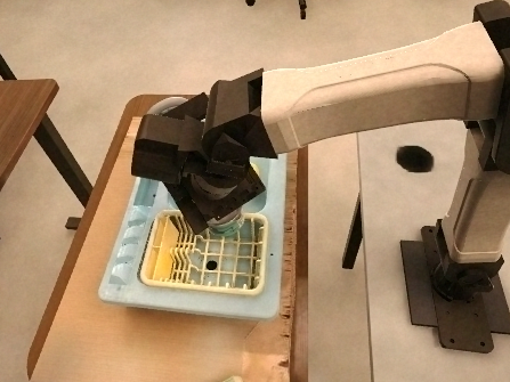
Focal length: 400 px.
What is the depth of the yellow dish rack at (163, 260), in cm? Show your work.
Physical size ~ 18.4 cm
Edges: (147, 247), (266, 255)
Size in pixels = sqrt((266 - 147)**2 + (255 - 247)**2) = 119 px
Depth = focal length * physical size / size in pixels = 400 * 18.4 / 119 = 61.8 cm
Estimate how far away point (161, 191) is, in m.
0.69
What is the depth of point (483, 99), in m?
0.30
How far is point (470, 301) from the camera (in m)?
0.60
